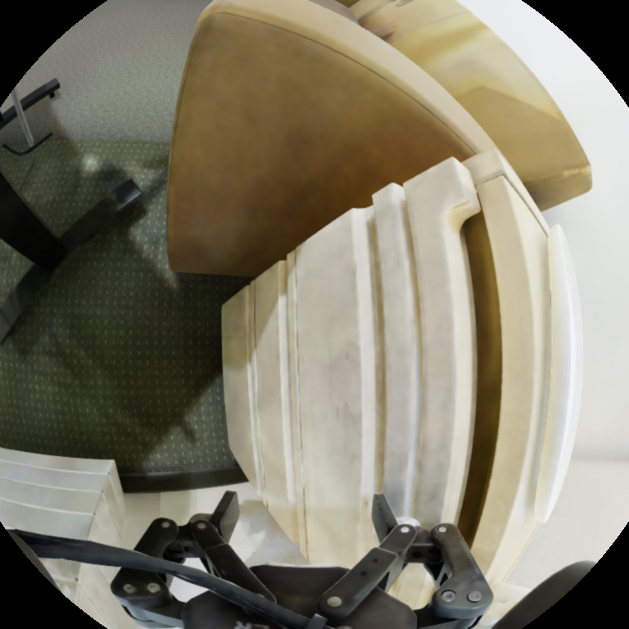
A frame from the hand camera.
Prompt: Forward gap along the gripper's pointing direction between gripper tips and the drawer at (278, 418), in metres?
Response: 0.149 m

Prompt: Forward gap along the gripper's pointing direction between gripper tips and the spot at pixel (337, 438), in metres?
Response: 0.039 m

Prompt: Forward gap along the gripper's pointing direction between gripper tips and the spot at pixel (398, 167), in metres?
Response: 0.058 m

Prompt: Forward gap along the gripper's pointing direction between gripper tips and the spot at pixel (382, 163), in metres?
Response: 0.053 m

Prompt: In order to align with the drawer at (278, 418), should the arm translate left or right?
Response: left

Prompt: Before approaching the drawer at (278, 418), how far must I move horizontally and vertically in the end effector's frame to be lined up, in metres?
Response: left by 0.038 m / up by 0.012 m

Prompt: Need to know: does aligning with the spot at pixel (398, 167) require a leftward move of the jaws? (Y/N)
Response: N

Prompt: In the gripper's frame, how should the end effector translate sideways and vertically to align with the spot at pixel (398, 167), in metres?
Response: right by 0.095 m / up by 0.286 m

